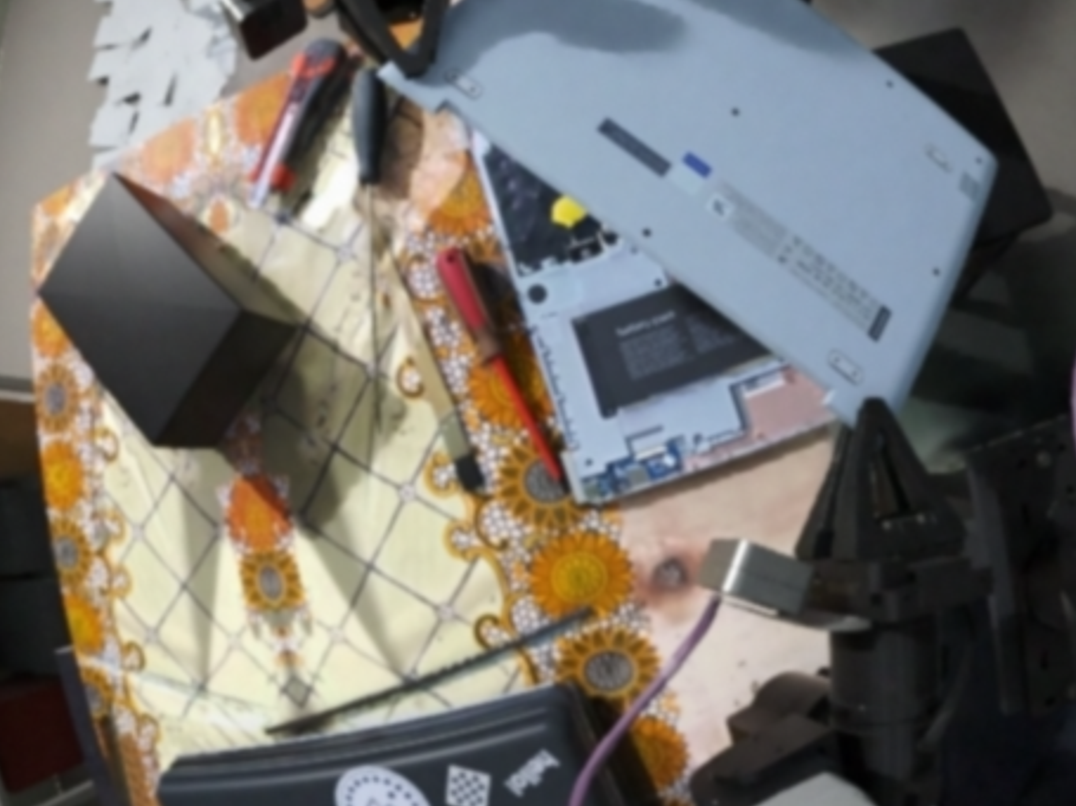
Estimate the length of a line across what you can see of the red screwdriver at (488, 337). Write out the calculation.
Physical span ≈ 19.3 cm
Opposite edges: (444, 249), (566, 493)
Apparent span = √((566 − 444)² + (493 − 249)²) = 273 px
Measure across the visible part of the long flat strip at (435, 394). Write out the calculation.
Physical span ≈ 20.7 cm
Opposite edges: (373, 239), (474, 488)
Apparent span = √((474 − 373)² + (488 − 239)²) = 269 px
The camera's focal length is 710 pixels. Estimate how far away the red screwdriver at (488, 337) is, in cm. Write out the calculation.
Depth = focal length × physical span ÷ apparent span = 710 × 19.3 ÷ 273 = 50.2 cm
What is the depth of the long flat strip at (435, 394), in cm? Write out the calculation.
Depth = focal length × physical span ÷ apparent span = 710 × 20.7 ÷ 269 = 54.6 cm
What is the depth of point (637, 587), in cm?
46.9
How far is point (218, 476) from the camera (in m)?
0.532
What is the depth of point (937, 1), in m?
1.423
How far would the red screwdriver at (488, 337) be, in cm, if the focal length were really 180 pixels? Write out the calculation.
Depth = focal length × physical span ÷ apparent span = 180 × 19.3 ÷ 273 = 12.7 cm
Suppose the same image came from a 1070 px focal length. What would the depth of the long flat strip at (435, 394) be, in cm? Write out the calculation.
Depth = focal length × physical span ÷ apparent span = 1070 × 20.7 ÷ 269 = 82.3 cm
